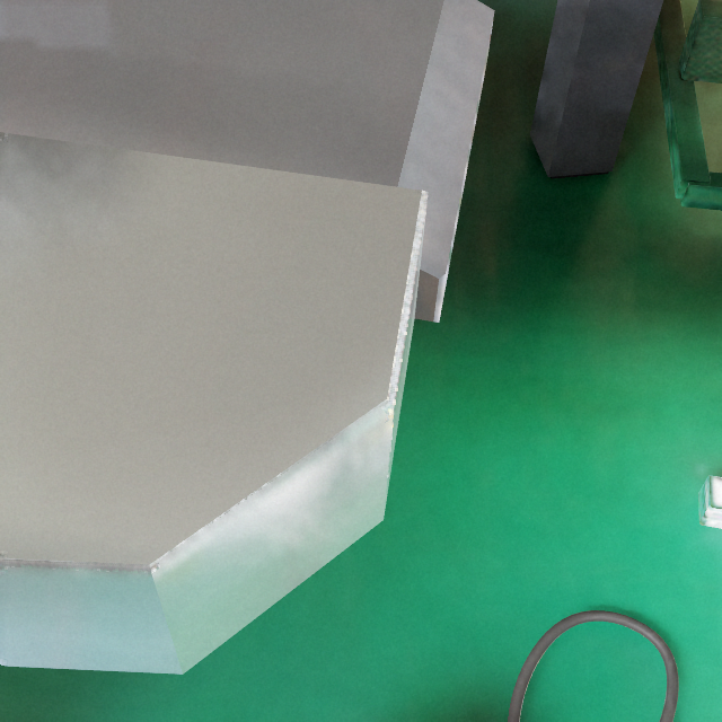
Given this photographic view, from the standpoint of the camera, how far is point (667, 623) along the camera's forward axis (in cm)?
118.0

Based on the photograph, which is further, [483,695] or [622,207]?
[622,207]

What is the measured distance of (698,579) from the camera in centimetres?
121.9

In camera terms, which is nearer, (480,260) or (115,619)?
(115,619)

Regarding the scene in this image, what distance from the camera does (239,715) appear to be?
1.096m

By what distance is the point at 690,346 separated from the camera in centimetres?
146.2

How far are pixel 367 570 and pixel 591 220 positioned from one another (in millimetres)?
759

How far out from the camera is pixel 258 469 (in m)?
0.181

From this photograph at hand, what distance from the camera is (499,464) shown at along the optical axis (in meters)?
1.319

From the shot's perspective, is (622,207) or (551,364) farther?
(622,207)

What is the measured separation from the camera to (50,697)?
1.103m

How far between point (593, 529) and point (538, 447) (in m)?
0.141

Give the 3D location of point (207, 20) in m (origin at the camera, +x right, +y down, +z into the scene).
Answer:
(-0.050, -0.111, 0.313)

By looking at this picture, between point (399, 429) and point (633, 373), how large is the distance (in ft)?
1.198

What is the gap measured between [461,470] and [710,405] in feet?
1.269

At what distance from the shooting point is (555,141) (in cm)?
163.2

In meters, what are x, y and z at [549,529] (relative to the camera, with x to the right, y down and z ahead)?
(0.247, 0.221, 1.258)
